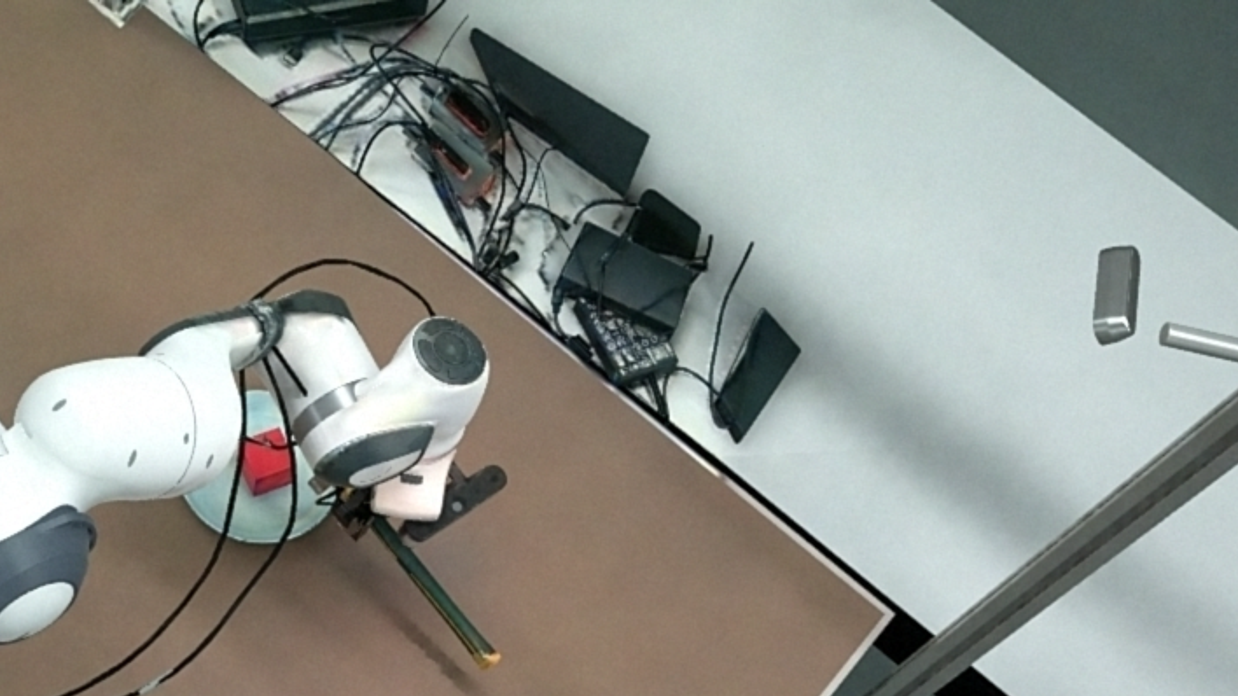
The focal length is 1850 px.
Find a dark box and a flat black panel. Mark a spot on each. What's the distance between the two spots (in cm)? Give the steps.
Dark box: pixel (626, 348), depth ~ 217.1 cm
Flat black panel: pixel (560, 132), depth ~ 228.8 cm
Difference across the image ~ 28.5 cm
Depth difference = 228.8 - 217.1 = 11.7 cm
Total distance = sqrt(difference across the image**2 + depth difference**2) = sqrt(28.5**2 + 11.7**2) = 30.8 cm
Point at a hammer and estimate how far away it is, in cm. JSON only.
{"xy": [476, 640], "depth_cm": 190.7}
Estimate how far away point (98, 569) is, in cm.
198.6
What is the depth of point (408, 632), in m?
2.009
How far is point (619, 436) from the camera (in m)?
2.142
